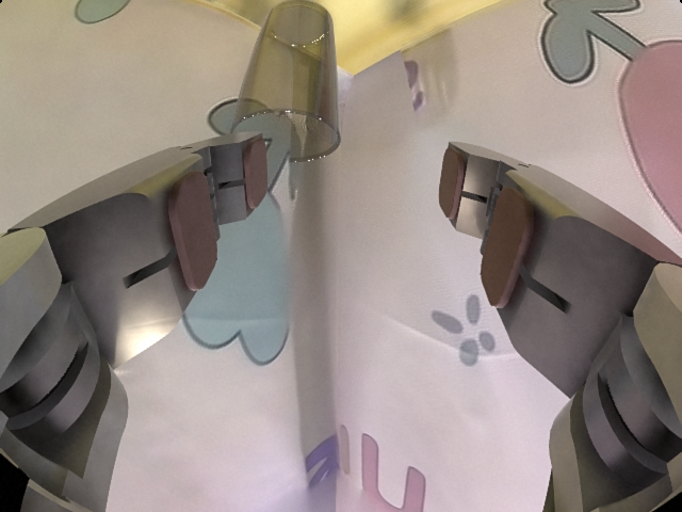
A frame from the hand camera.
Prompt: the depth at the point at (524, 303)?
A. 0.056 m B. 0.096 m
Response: A.

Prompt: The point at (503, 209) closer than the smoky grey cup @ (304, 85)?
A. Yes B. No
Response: A.

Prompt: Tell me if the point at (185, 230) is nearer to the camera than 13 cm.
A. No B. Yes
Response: B.

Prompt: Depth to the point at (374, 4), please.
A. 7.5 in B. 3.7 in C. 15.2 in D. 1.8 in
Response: A.

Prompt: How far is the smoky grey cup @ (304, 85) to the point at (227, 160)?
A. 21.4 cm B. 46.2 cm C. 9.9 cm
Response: C.

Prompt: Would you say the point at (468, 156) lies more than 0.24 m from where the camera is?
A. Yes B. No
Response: B.

